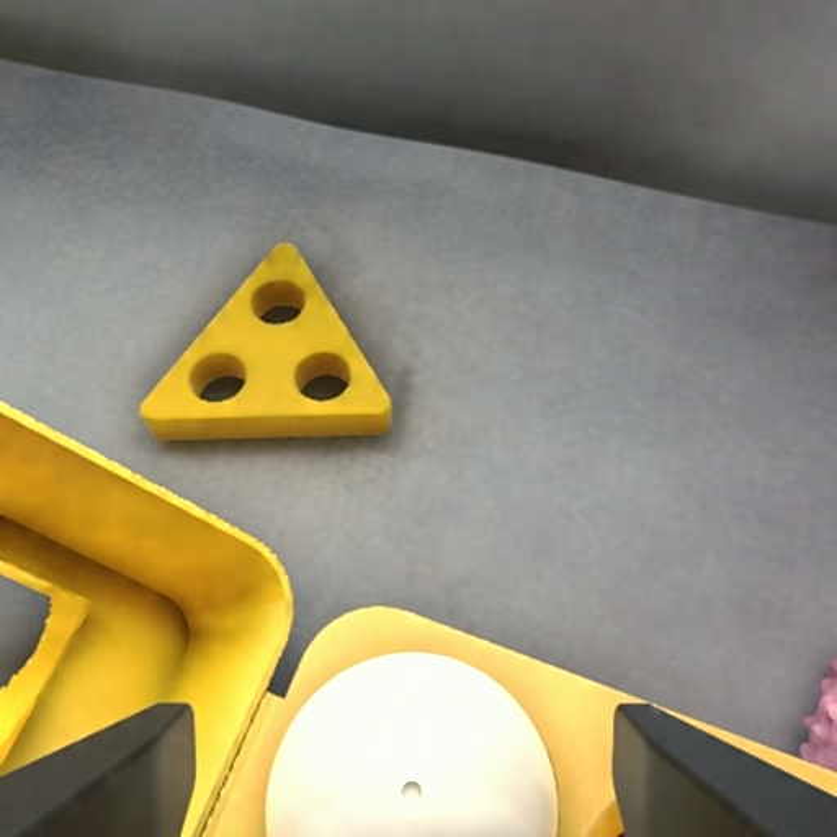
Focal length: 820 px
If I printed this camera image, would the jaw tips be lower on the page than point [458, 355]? yes
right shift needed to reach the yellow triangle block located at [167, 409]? no
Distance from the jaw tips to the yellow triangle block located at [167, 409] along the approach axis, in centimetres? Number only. 7.4
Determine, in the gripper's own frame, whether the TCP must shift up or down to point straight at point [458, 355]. up
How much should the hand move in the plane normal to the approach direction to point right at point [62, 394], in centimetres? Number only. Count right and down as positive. [-7.7, -3.4]
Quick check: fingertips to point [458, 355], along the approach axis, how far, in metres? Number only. 0.095
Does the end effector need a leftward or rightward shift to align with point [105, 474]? left
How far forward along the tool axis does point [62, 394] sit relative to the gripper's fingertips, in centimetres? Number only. 8.7
